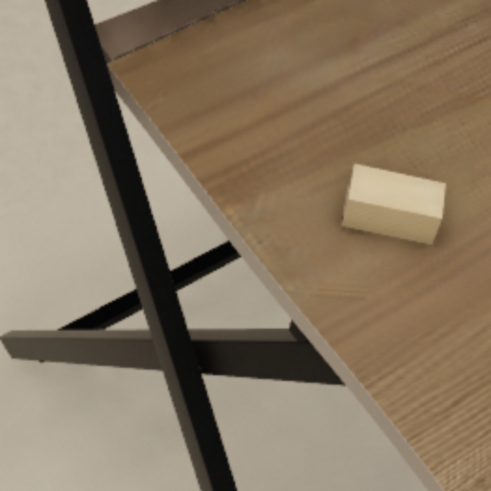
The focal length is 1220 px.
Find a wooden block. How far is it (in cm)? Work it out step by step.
Pixel: (374, 210)
Endpoints: (345, 194), (442, 214)
Span in the image = sqrt((442 - 345)**2 + (214 - 194)**2) = 99 px
Physical span ~ 6.2 cm
Depth = focal length * physical span / span in the image = 1220 * 6.2 / 99 = 76.4 cm
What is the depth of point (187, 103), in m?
0.841
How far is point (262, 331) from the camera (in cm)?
84.4
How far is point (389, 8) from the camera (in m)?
0.930
